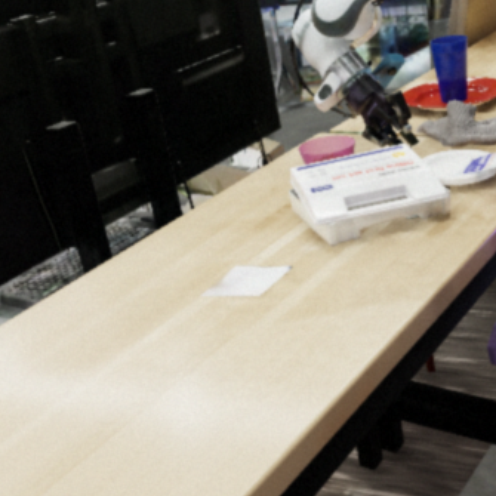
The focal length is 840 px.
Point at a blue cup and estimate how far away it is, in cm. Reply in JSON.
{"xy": [449, 52], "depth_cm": 196.6}
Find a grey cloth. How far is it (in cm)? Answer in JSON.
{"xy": [459, 123], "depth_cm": 175.8}
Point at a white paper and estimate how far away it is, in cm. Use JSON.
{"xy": [246, 276], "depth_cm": 132.3}
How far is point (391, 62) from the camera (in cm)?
168.4
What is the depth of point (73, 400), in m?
1.071
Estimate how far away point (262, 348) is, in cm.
111.4
